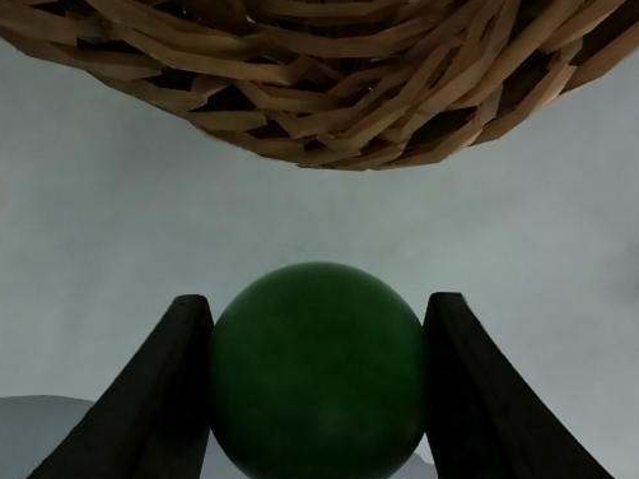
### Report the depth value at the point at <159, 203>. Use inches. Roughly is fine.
6

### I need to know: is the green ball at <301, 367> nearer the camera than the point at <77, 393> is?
yes

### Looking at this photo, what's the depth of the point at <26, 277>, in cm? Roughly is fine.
19

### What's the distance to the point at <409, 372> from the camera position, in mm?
68

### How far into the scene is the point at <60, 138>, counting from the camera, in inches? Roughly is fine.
5

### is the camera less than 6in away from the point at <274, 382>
yes

